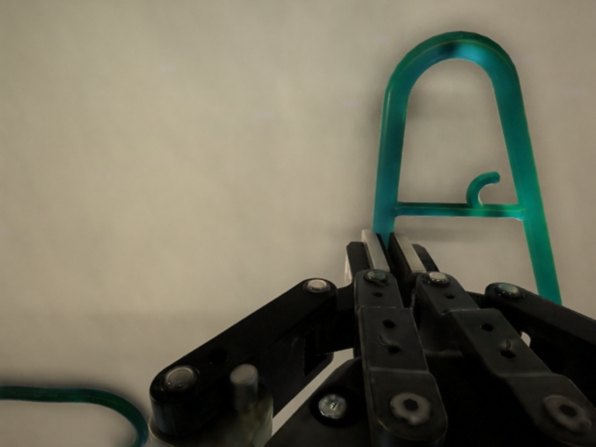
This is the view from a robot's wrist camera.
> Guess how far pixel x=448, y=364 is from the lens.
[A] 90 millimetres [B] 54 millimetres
A
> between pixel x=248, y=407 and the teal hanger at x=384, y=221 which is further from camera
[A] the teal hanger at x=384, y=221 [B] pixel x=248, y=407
A
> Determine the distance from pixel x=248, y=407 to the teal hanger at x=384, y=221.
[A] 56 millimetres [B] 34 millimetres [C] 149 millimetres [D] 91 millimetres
D
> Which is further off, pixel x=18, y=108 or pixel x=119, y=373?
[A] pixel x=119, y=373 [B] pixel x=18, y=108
A
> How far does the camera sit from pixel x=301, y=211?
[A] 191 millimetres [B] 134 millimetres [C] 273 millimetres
A
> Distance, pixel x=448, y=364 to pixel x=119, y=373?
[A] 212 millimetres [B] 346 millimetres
A
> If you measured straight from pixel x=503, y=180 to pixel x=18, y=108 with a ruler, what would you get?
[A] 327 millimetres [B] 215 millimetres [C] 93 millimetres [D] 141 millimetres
B
